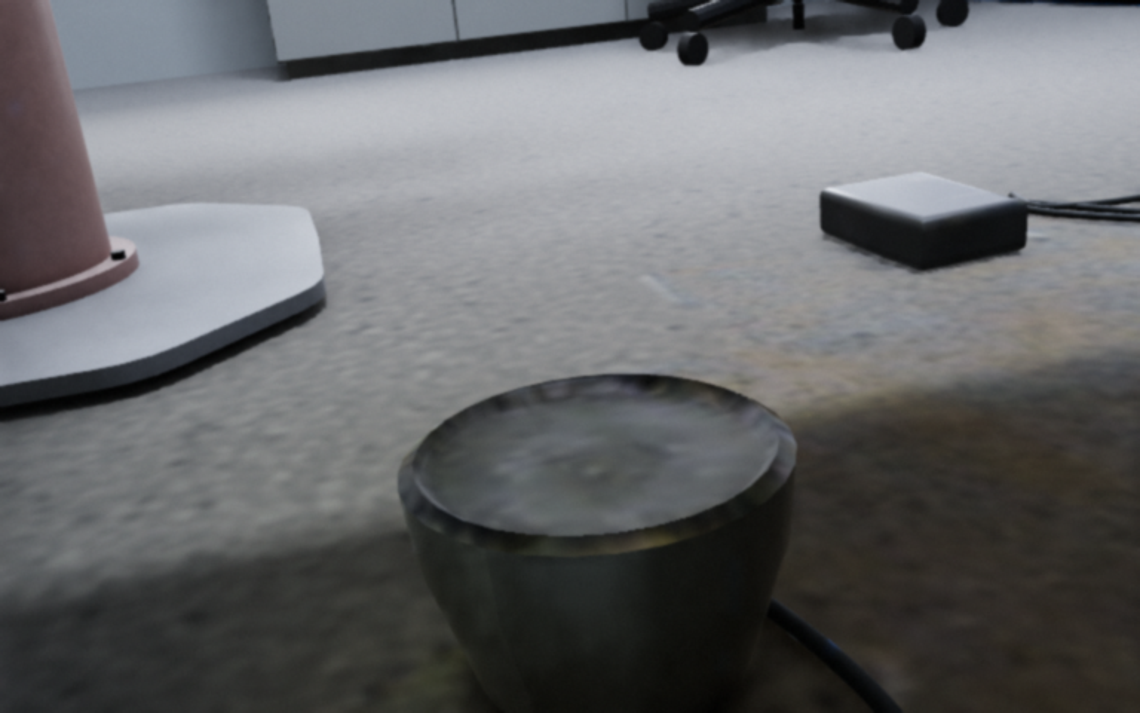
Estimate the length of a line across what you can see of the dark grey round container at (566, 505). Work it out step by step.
True span ~ 10.6 cm
Edges: (411, 543), (788, 543)
Apparent span = 788 - 411 = 377 px
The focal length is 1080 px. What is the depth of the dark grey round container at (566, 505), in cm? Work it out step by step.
Distance from the camera = focal length * true span / apparent span = 1080 * 10.6 / 377 = 30.4 cm
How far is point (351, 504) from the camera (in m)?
0.462
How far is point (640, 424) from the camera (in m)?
0.345
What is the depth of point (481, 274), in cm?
77.9
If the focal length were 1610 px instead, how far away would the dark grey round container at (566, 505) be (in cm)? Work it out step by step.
Distance from the camera = focal length * true span / apparent span = 1610 * 10.6 / 377 = 45.3 cm
